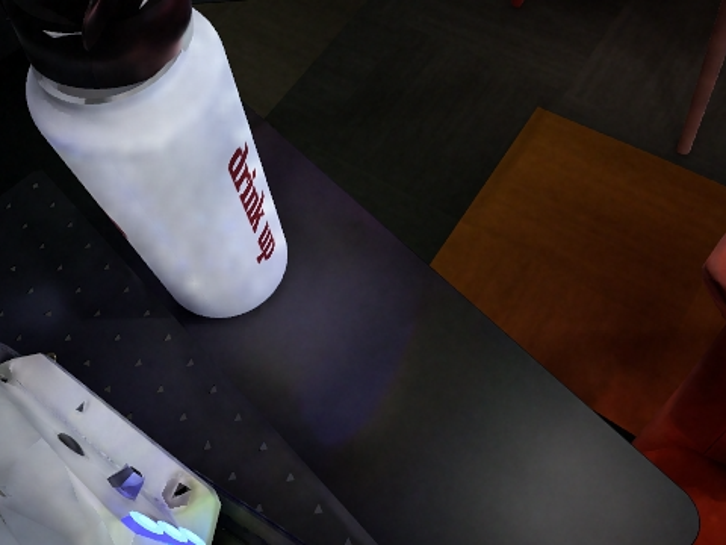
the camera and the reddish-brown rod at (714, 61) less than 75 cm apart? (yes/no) no
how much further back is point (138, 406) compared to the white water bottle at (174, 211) 9.7 cm
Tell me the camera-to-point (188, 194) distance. 29.7 cm
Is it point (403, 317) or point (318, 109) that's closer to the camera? point (403, 317)
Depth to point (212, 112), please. 27.3 cm
